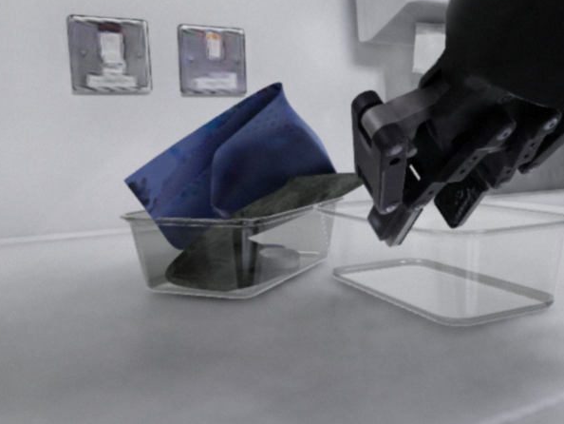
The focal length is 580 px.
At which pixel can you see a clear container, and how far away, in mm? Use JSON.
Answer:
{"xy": [249, 260], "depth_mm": 375}

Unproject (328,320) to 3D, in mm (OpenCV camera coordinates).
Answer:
(28, 60, 331)

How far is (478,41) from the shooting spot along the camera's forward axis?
0.627ft

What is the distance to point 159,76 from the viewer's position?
71.5 cm

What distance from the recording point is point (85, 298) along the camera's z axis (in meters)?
0.409

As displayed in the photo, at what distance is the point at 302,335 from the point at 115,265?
0.256m

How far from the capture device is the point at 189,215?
0.401 m

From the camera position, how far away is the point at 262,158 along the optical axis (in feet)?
1.226

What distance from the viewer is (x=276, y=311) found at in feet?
1.165

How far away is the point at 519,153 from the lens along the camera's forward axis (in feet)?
0.824

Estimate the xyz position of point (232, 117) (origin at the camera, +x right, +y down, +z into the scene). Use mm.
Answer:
(-28, -57, 345)

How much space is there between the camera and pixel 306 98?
0.802 meters
